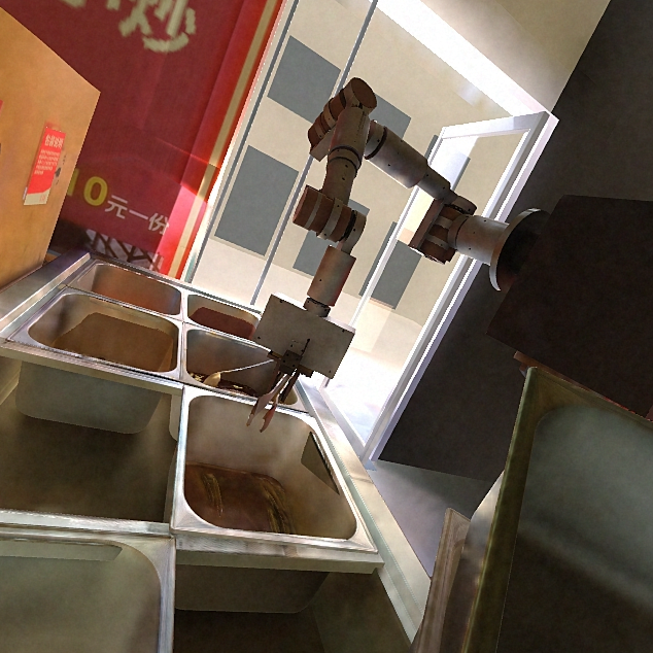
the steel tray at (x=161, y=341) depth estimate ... 37.8 in
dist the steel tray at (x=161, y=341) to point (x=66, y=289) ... 8.9 in
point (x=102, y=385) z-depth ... 26.5 in
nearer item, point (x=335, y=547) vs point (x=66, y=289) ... point (x=335, y=547)
